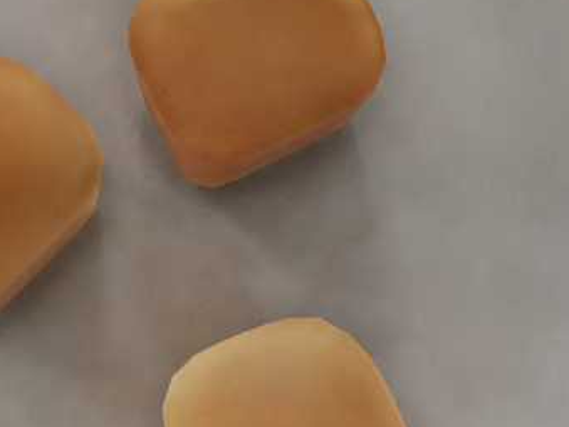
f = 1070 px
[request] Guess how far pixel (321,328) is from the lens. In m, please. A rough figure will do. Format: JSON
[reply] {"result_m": 0.22}
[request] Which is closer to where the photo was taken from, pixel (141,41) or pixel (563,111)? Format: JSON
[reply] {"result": "pixel (141,41)"}
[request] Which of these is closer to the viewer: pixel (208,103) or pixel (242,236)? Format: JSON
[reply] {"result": "pixel (208,103)"}
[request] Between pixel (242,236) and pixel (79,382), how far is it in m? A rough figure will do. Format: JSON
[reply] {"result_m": 0.06}
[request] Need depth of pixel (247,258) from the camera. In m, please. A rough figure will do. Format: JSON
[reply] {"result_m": 0.27}
